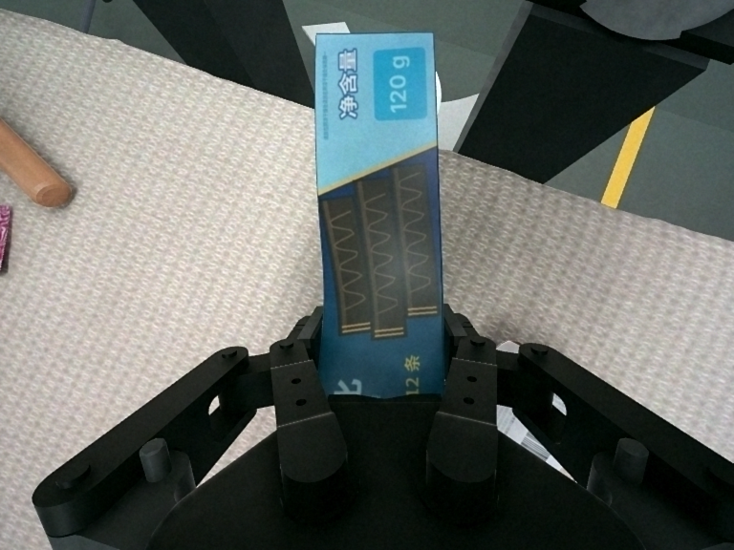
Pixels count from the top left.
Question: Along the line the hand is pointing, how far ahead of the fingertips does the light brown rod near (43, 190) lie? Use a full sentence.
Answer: In the gripper's forward direction, the gap from the tips to the light brown rod near (43, 190) measures 9.5 centimeters.

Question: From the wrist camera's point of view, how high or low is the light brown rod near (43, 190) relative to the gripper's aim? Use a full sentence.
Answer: In the gripper's frame, the light brown rod near (43, 190) sits relative to its pointing line, up or down, at 6.2 centimeters up.

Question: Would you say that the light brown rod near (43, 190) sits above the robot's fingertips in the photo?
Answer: Yes.

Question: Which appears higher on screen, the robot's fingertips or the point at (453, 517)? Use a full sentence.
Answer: In the photo, the robot's fingertips appear higher than the point at (453, 517).

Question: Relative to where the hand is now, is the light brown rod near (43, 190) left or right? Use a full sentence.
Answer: The lateral correction needed for the light brown rod near (43, 190) is to the left.

